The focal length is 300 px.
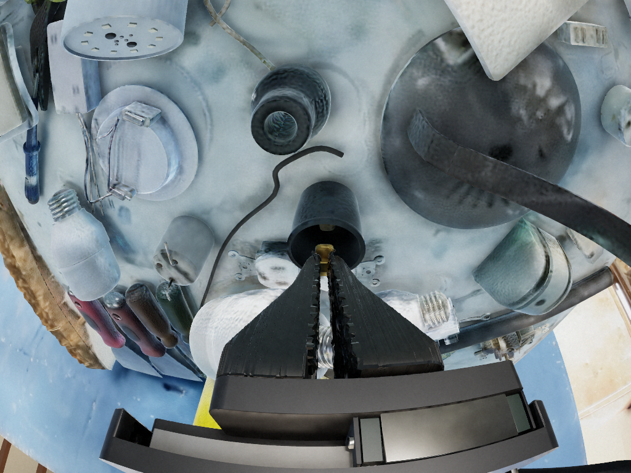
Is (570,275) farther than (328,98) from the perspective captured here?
Yes

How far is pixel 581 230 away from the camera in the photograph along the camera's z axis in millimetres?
85

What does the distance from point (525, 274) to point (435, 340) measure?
95 millimetres

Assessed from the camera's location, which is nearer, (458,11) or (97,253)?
(458,11)

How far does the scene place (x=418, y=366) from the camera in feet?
0.20

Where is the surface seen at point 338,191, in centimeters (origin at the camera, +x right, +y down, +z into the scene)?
(1.2, -2.4, 15.8)

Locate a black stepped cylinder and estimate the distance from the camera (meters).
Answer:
(282, 121), 0.131 meters

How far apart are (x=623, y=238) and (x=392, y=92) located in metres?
0.12

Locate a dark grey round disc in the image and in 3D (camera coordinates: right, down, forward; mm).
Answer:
(512, 154), at (106, -44, 134)

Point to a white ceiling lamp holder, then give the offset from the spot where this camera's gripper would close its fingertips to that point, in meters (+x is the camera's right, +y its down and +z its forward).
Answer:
[140,116], offset (-0.094, -0.075, -0.010)

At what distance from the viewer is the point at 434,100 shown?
0.12 metres

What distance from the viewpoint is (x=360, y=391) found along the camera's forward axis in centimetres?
5.5

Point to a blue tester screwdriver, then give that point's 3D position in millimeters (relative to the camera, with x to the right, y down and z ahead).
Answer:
[31,157], at (-206, -57, 145)

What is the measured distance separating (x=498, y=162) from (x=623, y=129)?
0.356 feet

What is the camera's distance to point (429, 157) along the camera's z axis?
11.7 centimetres

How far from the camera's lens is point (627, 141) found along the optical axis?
0.10 metres

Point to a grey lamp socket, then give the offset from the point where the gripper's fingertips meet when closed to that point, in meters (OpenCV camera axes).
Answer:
(184, 265), offset (-0.084, 0.005, 0.035)

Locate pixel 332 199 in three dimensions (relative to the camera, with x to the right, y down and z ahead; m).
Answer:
(0.009, -0.019, 0.151)

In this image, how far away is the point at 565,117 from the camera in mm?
115

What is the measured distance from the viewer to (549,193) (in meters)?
0.09

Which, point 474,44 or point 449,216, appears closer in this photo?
point 474,44

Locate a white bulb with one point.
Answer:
[85, 278]
